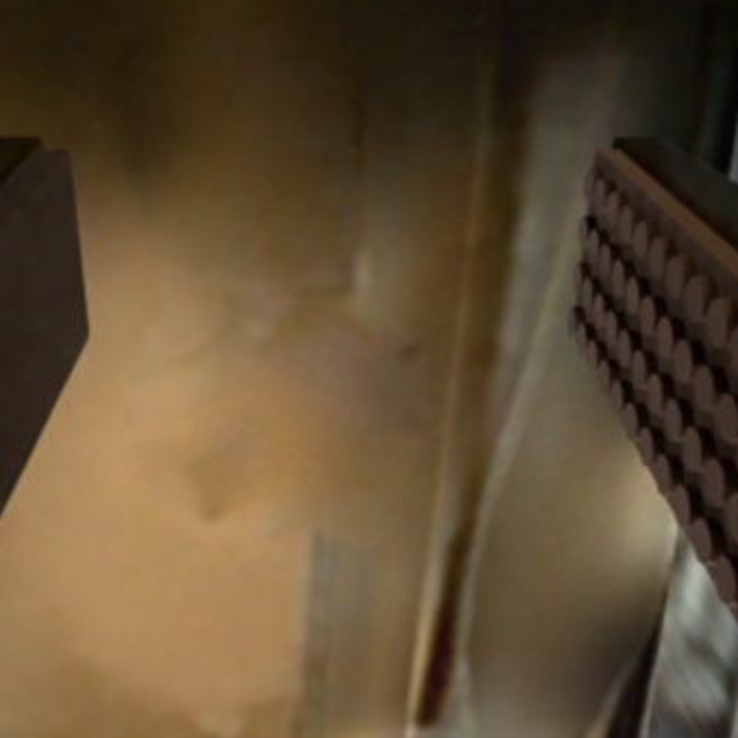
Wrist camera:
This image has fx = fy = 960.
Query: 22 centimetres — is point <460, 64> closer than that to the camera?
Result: Yes
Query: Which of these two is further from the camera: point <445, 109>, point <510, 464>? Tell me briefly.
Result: point <510, 464>
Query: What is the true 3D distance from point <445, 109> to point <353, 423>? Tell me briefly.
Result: Looks like 4.4 centimetres.
